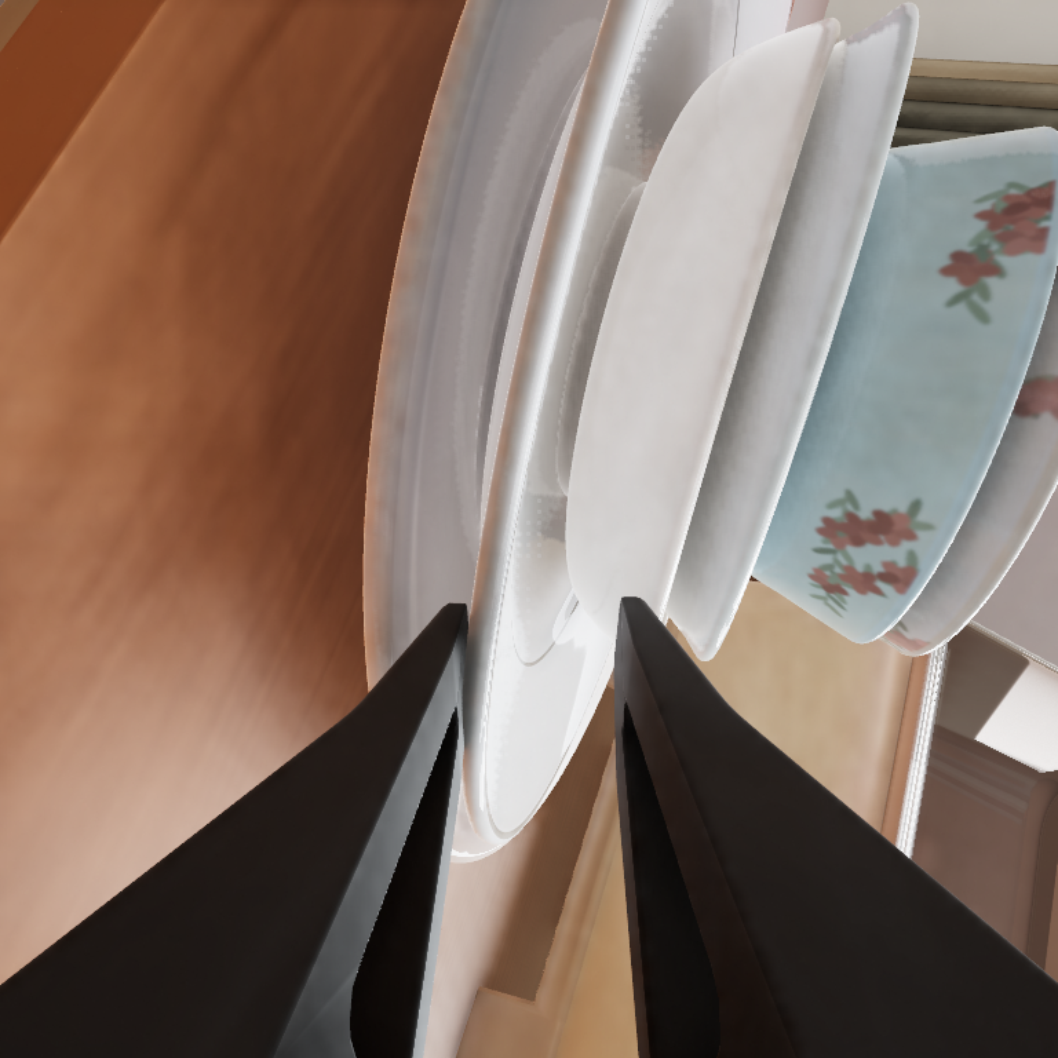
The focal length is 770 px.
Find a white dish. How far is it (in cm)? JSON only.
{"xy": [725, 193], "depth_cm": 12.5}
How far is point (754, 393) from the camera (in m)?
0.127
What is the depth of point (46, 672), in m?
0.093
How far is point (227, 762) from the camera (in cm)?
13.2
